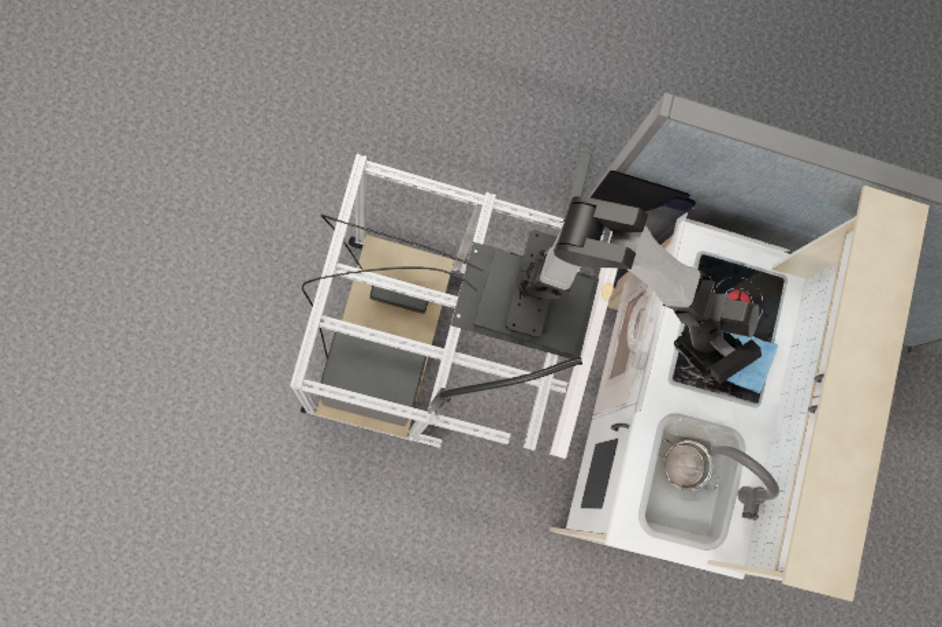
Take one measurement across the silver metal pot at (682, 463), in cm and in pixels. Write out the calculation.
Real size ~ 10.2 cm
Edges: (688, 439), (688, 490)
Size in the image = 490 - 439 = 51 px
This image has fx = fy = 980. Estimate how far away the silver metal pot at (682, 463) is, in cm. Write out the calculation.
Depth = focal length * real size / size in the image = 980 * 10.2 / 51 = 196.0 cm
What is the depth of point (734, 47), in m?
2.735
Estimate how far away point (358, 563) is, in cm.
241.6
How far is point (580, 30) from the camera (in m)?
2.666
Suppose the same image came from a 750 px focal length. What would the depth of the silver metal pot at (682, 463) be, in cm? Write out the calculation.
Depth = focal length * real size / size in the image = 750 * 10.2 / 51 = 150.0 cm
